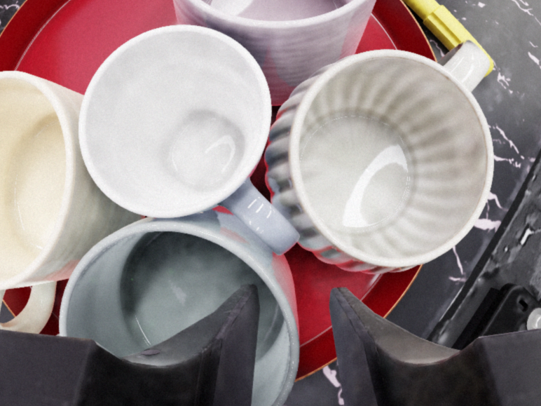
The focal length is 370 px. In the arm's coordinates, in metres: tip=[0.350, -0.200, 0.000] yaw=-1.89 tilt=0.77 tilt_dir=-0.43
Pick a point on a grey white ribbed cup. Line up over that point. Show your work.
Grey white ribbed cup: pixel (388, 184)
Spot straight below the gripper: (287, 272)
Offset right in the image: about 0.061 m
Offset up in the image: about 0.041 m
Image right, in the arm's axes = (cos(yaw), sin(yaw)) = (cos(-1.89), sin(-1.89)) = (-0.314, -0.949)
Image up, in the arm's axes = (-sin(yaw), cos(yaw)) = (0.949, -0.314)
Move = offset right * image right + offset up * image up = 0.061 * (-0.314, -0.949) + 0.041 * (0.949, -0.314) = (0.020, -0.071) m
Goal = tip + move = (0.350, -0.200) + (0.020, -0.071) = (0.370, -0.271) m
Distance to move = sqrt(0.020^2 + (-0.071)^2) = 0.074 m
Lined up to begin with (within 0.02 m)? 0.074 >= 0.02, so no
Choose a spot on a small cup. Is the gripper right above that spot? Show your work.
Small cup: pixel (187, 109)
Spot straight below the gripper: (287, 272)
Offset right in the image: about -0.050 m
Offset up in the image: about 0.086 m
Image right, in the arm's axes = (cos(yaw), sin(yaw)) = (cos(-1.89), sin(-1.89)) = (-0.314, -0.949)
Image up, in the arm's axes = (-sin(yaw), cos(yaw)) = (0.949, -0.314)
Move = offset right * image right + offset up * image up = -0.050 * (-0.314, -0.949) + 0.086 * (0.949, -0.314) = (0.097, 0.020) m
Goal = tip + move = (0.350, -0.200) + (0.097, 0.020) = (0.447, -0.180) m
Distance to move = sqrt(0.097^2 + 0.020^2) = 0.099 m
Lined up (within 0.02 m)? 0.099 >= 0.02, so no
